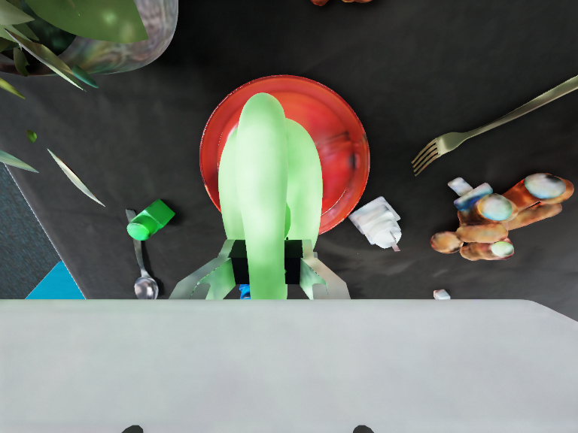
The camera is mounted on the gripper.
What three-part shift, in the hand's frame, reaches the silver spoon at x=145, y=287?
A: left by 24.9 cm, then down by 23.1 cm, then forward by 18.1 cm B: left by 24.9 cm, then up by 23.1 cm, then forward by 18.1 cm C: right by 24.9 cm, then down by 23.1 cm, then forward by 18.1 cm D: right by 24.9 cm, then up by 23.1 cm, then forward by 18.1 cm
A
How far does the gold fork at x=445, y=139 sit to either side of the jaws?
A: left by 19.2 cm B: right by 19.2 cm
B
Fingertips to the orange brown plush toy at x=475, y=216: how far?
A: 28.3 cm B: 13.0 cm
A
What's the forward offset of the green toy block at x=156, y=221 from the fingertips along the tool axis?
A: 31.6 cm B: 14.5 cm
B
distance gripper fingertips→the white plug adapter at x=375, y=219?
A: 2.3 cm B: 9.9 cm C: 20.3 cm D: 4.8 cm
C
What vertical jog, in the gripper frame, puts the fingertips in line with the gold fork at x=445, y=139?
A: up by 2.9 cm B: down by 2.9 cm
A
Looking at the image, is the green toy block at x=156, y=221 situated on the gripper's left or right?
A: right B: left
B
